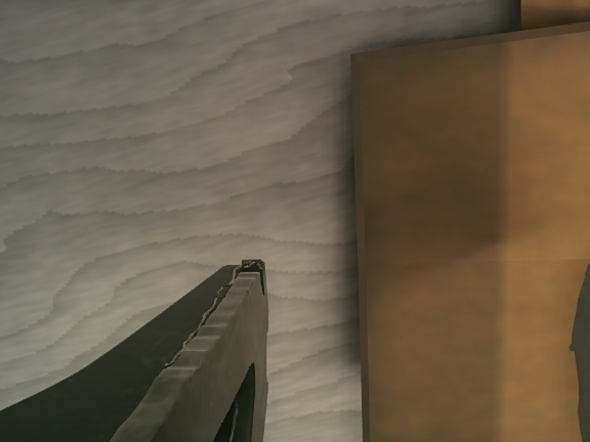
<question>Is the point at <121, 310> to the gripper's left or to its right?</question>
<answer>Left</answer>
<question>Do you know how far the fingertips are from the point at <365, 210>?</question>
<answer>1.9 centimeters</answer>
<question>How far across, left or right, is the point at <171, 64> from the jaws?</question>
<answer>Left by 3.9 centimeters</answer>
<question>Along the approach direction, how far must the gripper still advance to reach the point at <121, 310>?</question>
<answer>2.1 centimeters</answer>
